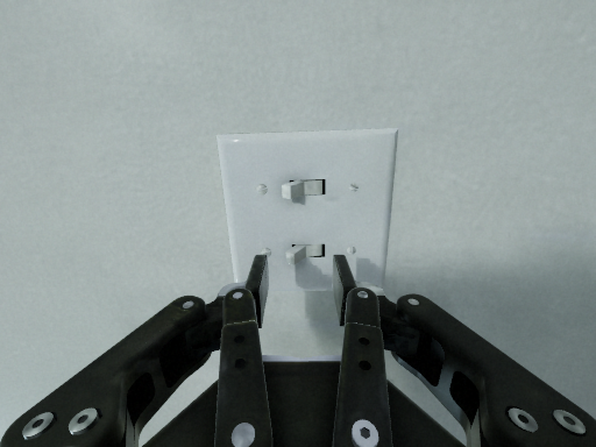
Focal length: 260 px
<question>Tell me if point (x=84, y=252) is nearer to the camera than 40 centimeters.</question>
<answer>yes</answer>
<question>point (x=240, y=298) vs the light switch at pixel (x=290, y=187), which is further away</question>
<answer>It would be the light switch at pixel (x=290, y=187).</answer>
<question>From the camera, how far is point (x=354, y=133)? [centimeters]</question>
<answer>Approximately 16.0 centimeters.</answer>
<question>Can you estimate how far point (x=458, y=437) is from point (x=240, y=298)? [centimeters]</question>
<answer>Best guess: 29.1 centimeters.</answer>
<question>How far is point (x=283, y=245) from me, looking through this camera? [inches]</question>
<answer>7.2 inches, roughly.</answer>
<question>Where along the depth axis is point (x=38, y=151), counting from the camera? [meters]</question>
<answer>About 0.170 meters from the camera.</answer>
